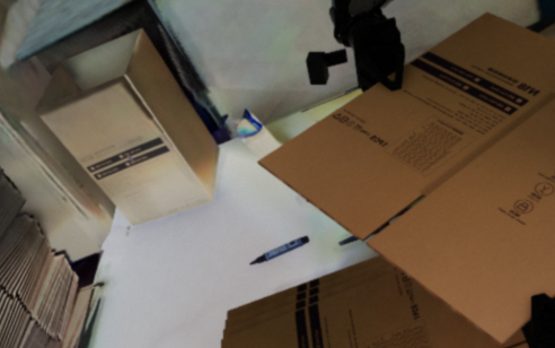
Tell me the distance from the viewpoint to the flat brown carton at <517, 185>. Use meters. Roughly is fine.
about 0.8 metres
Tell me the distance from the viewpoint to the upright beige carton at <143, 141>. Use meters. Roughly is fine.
about 1.5 metres
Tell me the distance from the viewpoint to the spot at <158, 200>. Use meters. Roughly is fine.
about 1.6 metres
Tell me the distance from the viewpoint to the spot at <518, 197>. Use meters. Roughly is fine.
about 0.8 metres
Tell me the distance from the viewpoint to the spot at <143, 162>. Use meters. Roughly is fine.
about 1.5 metres
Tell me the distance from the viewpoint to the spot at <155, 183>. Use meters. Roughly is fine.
about 1.6 metres
